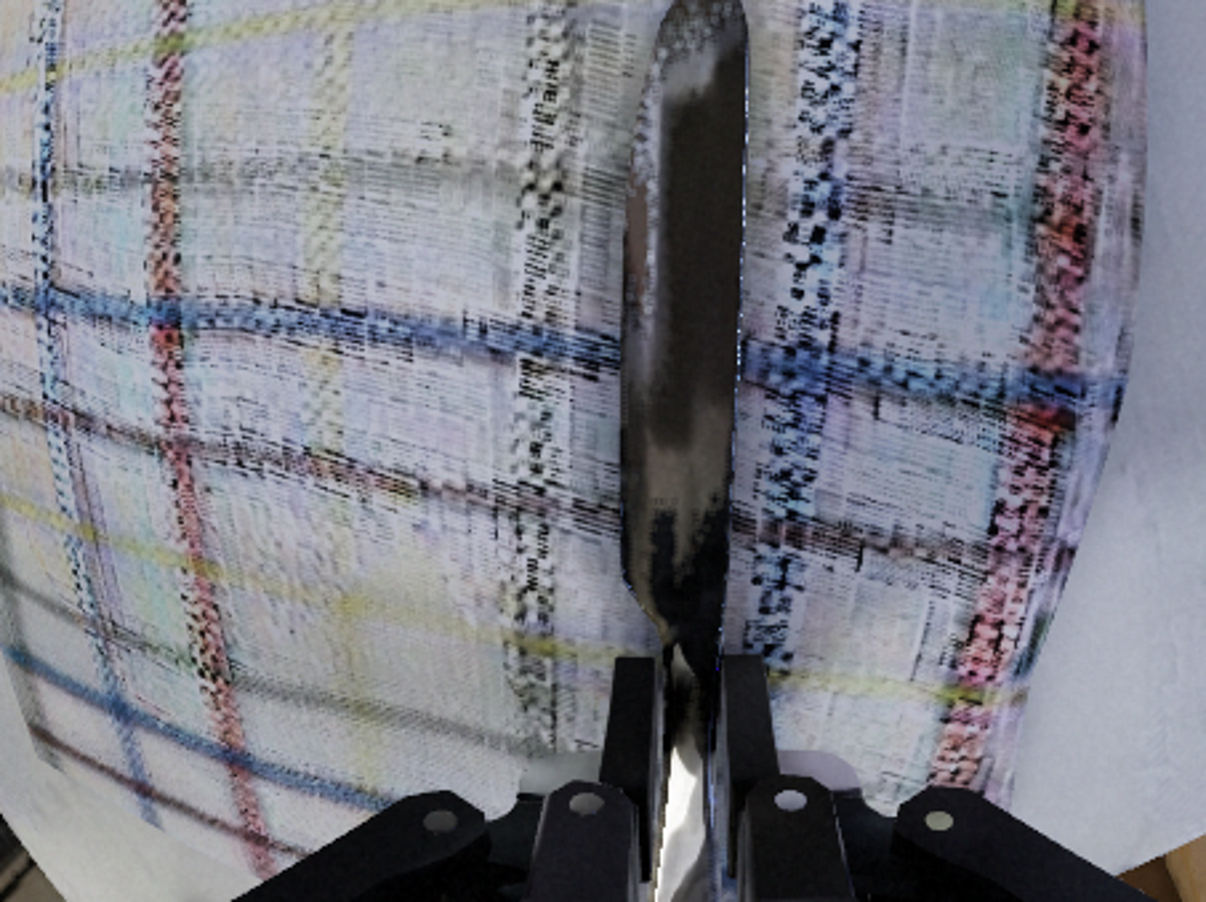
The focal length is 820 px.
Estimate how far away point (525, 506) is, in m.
0.147
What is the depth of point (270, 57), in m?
0.137
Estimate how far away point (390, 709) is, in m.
0.163
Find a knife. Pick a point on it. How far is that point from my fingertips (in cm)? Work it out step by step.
Where the fingertips would meet: pixel (688, 704), depth ≈ 14.2 cm
Knife: pixel (680, 123), depth ≈ 12.5 cm
Ahead = object depth - fingertip depth = 12.5 - 14.2 = -1.7 cm
Right of the fingertips ≈ -0.1 cm
Down from the fingertips ≈ -9.9 cm
Total distance = √(ahead² + right² + down²) = √((-1.7)² + (-0.1)² + (-9.9)²) = 10.0 cm
